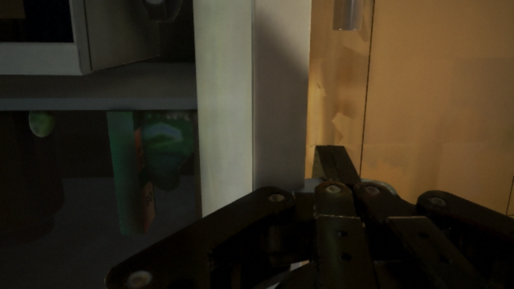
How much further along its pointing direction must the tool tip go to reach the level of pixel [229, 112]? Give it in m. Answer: 0.020
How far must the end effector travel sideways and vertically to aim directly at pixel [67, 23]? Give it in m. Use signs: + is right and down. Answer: (-0.261, -0.030)
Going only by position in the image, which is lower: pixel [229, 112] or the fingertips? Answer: the fingertips
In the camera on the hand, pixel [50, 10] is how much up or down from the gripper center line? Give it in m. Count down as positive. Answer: -0.045
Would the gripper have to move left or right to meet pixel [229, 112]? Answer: left
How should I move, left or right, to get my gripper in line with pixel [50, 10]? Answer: left
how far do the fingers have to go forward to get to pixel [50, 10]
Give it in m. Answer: 0.349
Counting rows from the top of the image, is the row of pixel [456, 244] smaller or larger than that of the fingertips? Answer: larger
